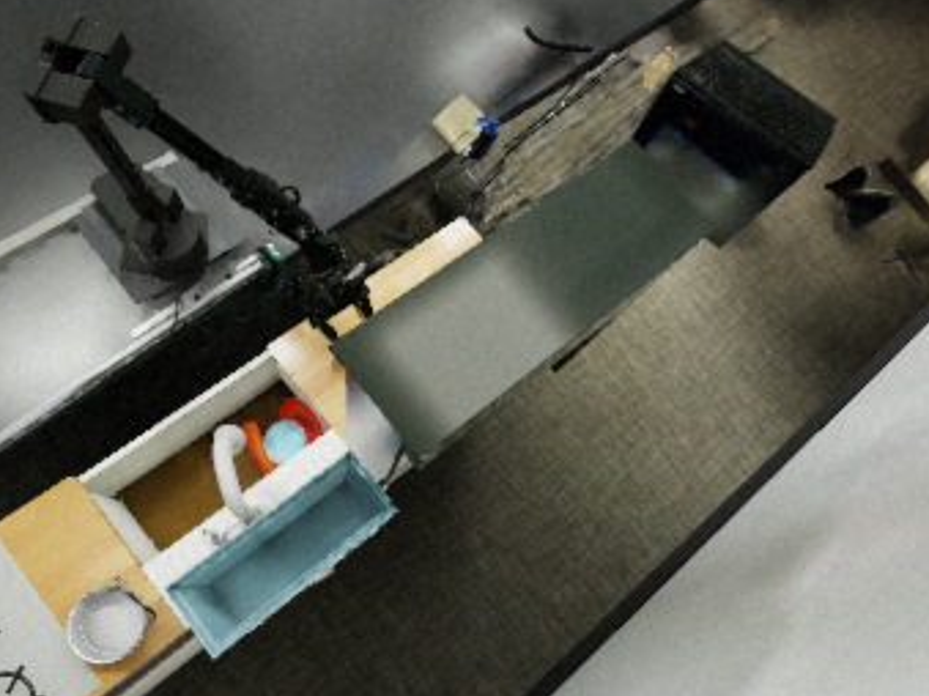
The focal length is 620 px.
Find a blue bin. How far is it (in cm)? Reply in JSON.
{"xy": [269, 557], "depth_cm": 81.8}
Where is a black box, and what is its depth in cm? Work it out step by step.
Pixel: (785, 121)
Edges: (693, 57), (823, 150)
Size in the image = sqrt((823 - 693)**2 + (150 - 57)**2) = 160 px
True size ~ 37.2 cm
Depth = focal length * true size / size in the image = 620 * 37.2 / 160 = 144.2 cm
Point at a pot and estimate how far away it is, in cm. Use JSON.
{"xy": [89, 634], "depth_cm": 81.0}
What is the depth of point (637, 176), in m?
0.596
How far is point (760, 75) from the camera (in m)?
1.473
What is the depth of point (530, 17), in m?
1.209
